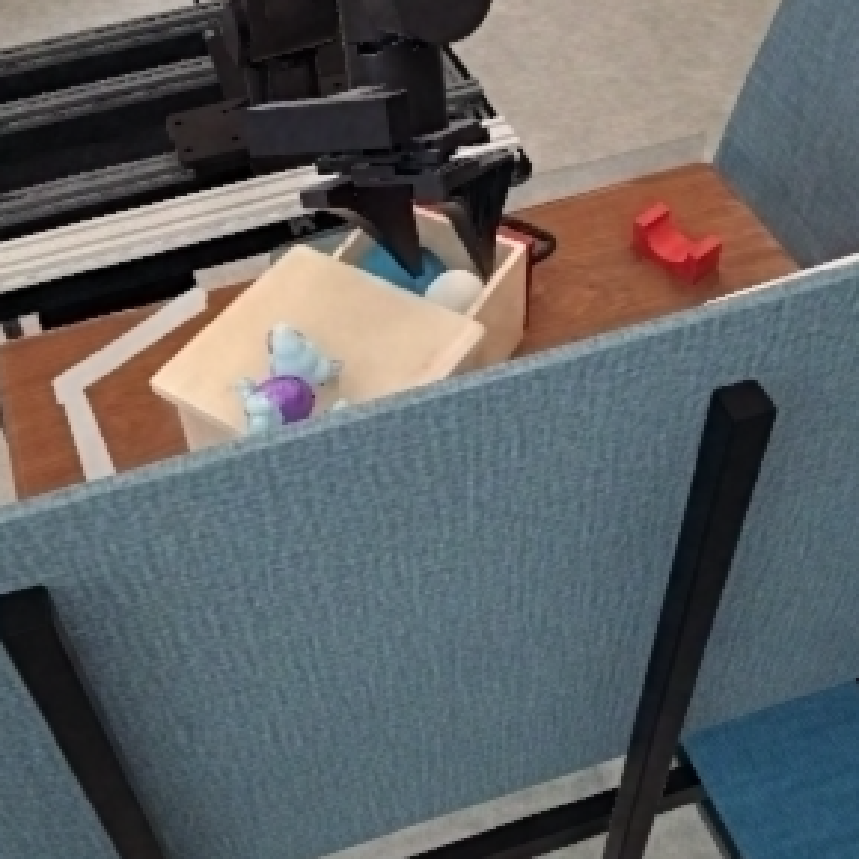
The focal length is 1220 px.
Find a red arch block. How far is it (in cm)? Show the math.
Location: (688, 257)
Edges: (636, 218), (715, 269)
Size in pixels = sqrt((715 - 636)^2 + (269 - 218)^2) = 94 px
True size: about 6.9 cm
Distance = focal length * true size / size in pixels = 1220 * 6.9 / 94 = 89.6 cm
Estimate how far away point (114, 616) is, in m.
0.505
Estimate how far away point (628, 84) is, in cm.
219.0
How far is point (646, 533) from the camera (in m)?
0.588
